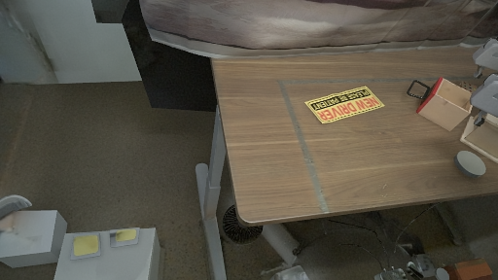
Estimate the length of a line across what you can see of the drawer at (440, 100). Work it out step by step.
Physical span ≈ 19.5 cm
Endpoints: (411, 84), (466, 115)
Span in pixels = √((466 − 411)² + (115 − 84)²) = 63 px
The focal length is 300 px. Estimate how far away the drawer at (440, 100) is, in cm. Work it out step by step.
Depth = focal length × physical span ÷ span in pixels = 300 × 19.5 ÷ 63 = 92.9 cm
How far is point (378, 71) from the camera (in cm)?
112.6
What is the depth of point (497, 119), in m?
0.886
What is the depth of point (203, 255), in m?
1.458
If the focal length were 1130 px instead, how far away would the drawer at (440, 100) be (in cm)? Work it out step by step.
Depth = focal length × physical span ÷ span in pixels = 1130 × 19.5 ÷ 63 = 349.8 cm
